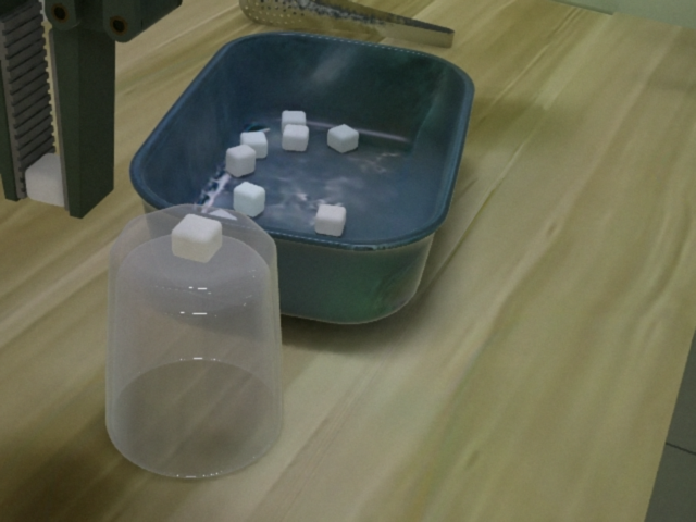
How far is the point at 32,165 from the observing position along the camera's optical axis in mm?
358

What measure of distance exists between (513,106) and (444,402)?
0.345 m

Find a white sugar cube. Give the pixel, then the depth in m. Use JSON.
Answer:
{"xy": [297, 136], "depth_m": 0.666}

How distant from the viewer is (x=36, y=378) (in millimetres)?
477

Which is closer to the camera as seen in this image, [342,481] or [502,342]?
[342,481]

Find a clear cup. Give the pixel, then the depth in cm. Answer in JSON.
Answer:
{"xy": [168, 382], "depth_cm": 40.6}

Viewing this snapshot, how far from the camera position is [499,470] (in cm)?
45.1

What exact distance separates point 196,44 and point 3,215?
282 millimetres

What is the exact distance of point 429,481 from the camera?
1.451ft

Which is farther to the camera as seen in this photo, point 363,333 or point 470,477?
point 363,333

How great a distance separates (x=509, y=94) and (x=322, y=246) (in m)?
0.355

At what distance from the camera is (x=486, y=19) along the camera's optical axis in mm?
912

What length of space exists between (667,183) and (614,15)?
0.317 metres

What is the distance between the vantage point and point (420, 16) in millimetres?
904

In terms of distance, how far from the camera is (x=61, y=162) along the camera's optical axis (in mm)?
347

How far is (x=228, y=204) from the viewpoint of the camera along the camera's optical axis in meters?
0.612

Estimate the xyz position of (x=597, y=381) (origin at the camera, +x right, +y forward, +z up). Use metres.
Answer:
(0.125, 0.507, -0.060)

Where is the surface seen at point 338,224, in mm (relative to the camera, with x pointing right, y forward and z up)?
(-5, 584, 21)

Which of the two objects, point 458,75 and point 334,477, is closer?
point 334,477
